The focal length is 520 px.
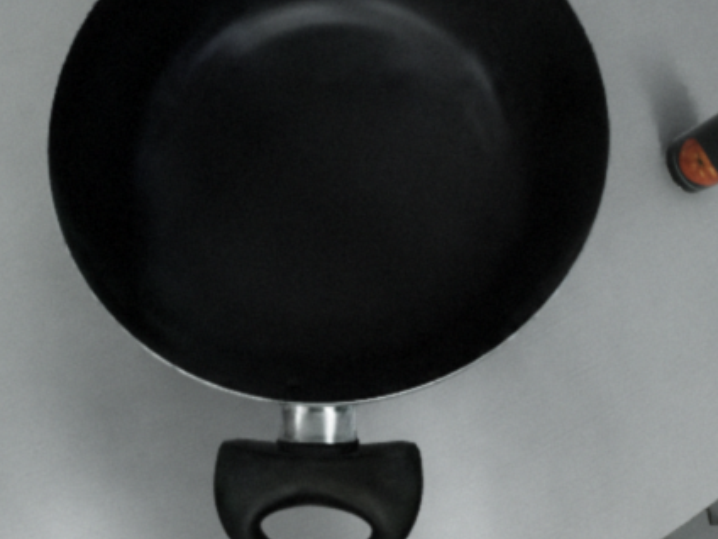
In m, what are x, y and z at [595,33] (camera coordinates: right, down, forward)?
(0.164, -0.164, 0.307)

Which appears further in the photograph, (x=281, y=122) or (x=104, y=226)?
(x=281, y=122)

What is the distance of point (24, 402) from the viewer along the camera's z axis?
0.936 feet

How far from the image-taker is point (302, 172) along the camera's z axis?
296 mm

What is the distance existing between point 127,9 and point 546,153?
234mm

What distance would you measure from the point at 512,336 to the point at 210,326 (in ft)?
0.527

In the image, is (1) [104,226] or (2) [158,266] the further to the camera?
(2) [158,266]

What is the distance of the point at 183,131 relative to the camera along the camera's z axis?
29.9 cm

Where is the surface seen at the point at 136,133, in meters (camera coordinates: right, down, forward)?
(-0.130, -0.080, 0.276)

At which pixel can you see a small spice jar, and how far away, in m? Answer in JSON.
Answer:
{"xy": [712, 165], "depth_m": 0.251}

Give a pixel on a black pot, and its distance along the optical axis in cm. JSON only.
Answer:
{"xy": [297, 139], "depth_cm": 29.8}

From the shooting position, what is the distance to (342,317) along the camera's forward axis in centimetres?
28.8

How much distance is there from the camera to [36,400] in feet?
0.937

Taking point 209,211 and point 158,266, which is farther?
point 209,211

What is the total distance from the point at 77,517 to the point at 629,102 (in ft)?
1.508

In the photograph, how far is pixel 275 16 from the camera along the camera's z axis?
299 mm

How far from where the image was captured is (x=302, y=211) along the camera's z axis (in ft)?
0.964

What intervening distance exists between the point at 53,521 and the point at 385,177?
315mm

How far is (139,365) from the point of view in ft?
0.944
